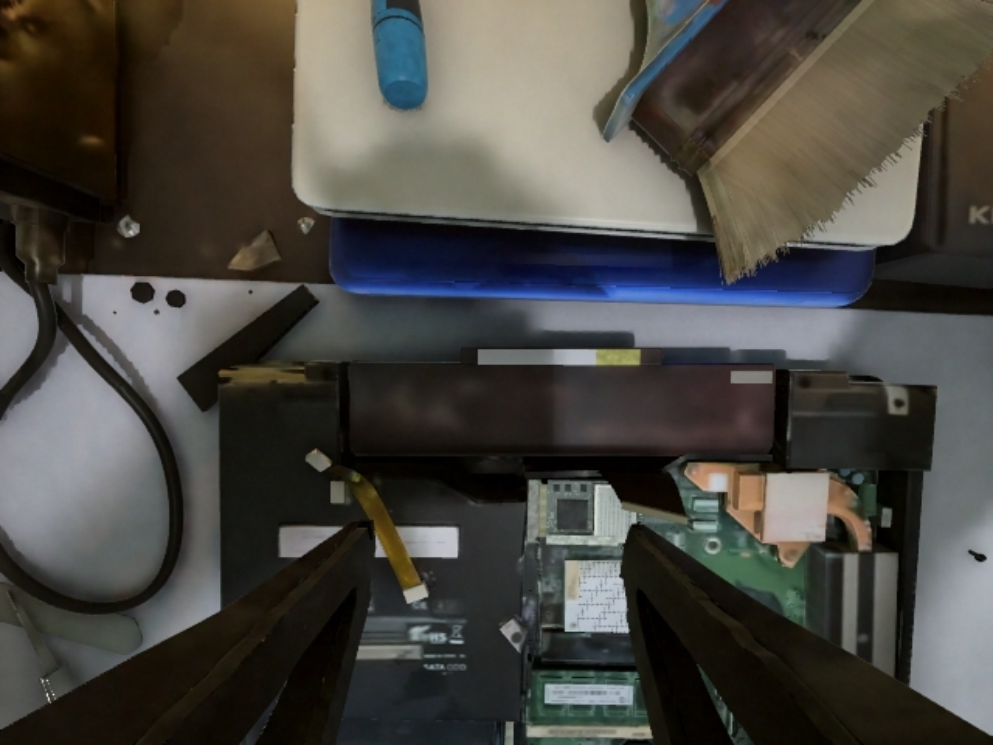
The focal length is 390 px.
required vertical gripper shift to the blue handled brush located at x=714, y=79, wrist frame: 115 mm up.
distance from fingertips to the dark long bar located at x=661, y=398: 118 mm.
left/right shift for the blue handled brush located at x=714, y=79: 71 mm right.
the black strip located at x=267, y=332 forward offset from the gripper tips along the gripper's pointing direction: 122 mm.
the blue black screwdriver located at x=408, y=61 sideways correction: 30 mm left.
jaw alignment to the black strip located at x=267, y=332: 119 mm left / 18 mm up.
